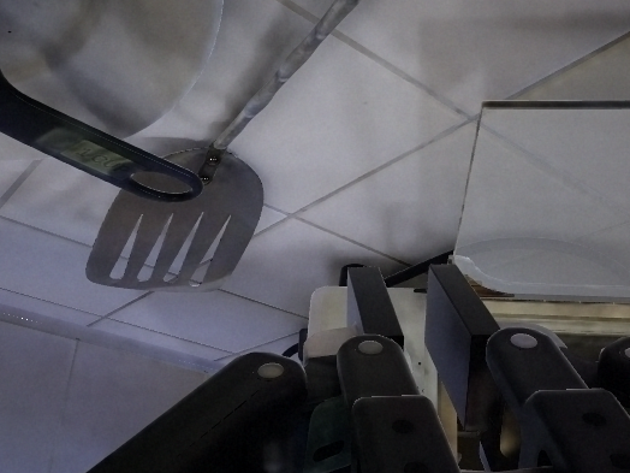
the fish slice @ (219, 194) z-depth ... 30.8 cm
d(point (608, 60), the fish slice @ (219, 194)) ... 16.1 cm
camera range to point (289, 206) ... 33.6 cm
deeper object, point (607, 364) vs point (608, 60) ... Point (608, 60)
